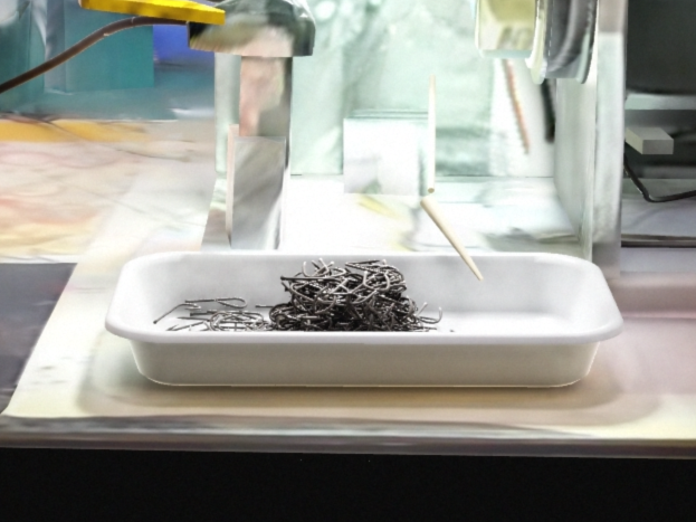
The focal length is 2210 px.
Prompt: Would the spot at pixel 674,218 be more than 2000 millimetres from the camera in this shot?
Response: no

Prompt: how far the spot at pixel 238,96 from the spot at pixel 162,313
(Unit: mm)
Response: 168

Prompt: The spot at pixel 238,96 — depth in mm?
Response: 958

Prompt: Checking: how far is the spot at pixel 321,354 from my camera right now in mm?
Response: 736

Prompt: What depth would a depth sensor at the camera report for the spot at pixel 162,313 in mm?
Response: 817

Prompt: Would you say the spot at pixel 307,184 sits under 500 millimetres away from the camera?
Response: no

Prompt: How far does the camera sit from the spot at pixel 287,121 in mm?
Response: 852

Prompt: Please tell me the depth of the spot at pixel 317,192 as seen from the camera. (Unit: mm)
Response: 944

